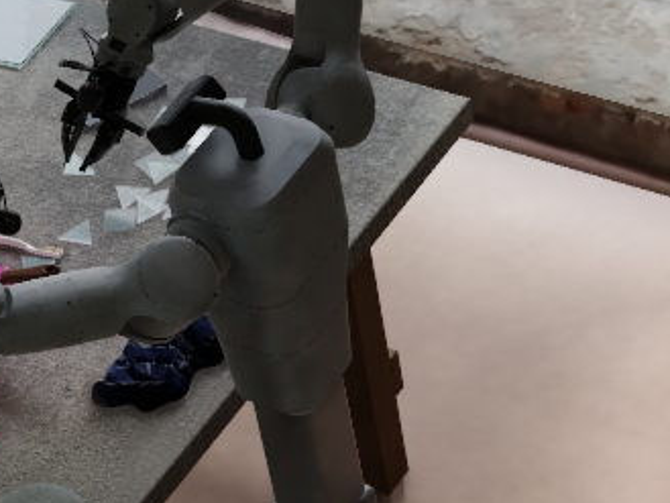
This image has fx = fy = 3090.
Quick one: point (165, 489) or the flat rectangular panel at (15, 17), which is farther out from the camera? The flat rectangular panel at (15, 17).
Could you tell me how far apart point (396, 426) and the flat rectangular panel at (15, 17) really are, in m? About 0.95 m.
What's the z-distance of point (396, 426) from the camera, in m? About 5.28 m.
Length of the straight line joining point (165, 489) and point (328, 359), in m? About 0.32 m.
